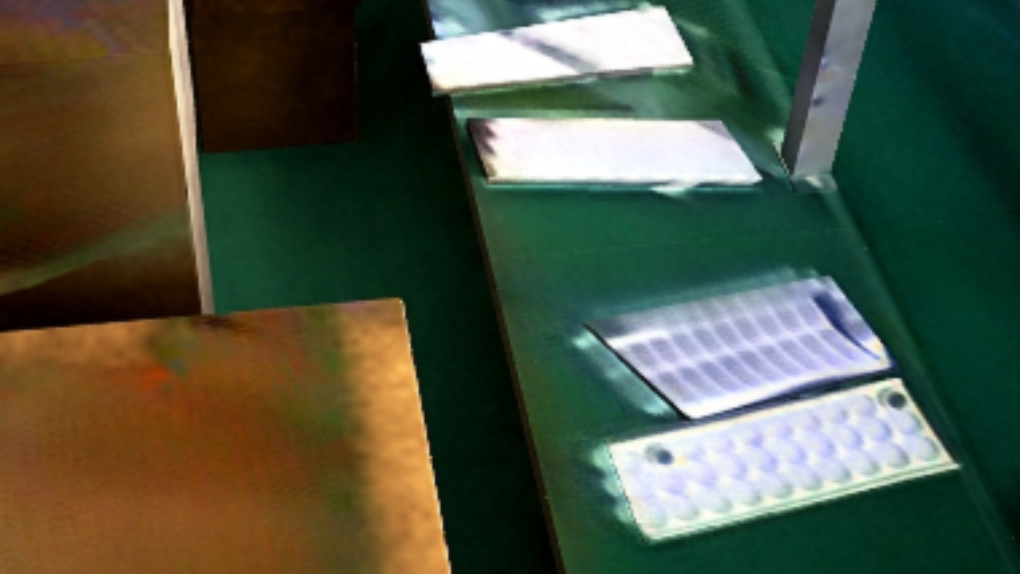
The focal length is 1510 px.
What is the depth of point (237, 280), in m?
2.482
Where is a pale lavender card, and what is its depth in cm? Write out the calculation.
Location: (696, 344)
Edges: (634, 372), (869, 328)
Size in the image = √((869 − 634)² + (372 − 328)²) = 239 px
Actual size ≈ 22.6 cm
Depth = focal length × actual size ÷ size in the image = 1510 × 22.6 ÷ 239 = 142.8 cm
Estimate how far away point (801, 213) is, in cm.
150.3
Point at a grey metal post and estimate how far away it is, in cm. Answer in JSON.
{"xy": [844, 4], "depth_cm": 138.9}
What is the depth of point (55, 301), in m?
1.768
